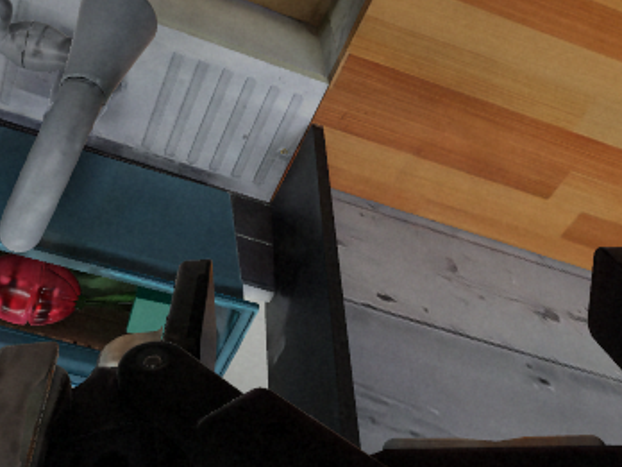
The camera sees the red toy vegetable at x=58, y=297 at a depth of 0.388 m.
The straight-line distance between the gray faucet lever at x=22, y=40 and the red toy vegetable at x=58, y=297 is 0.162 m.
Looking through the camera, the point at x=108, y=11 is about 0.281 m away.
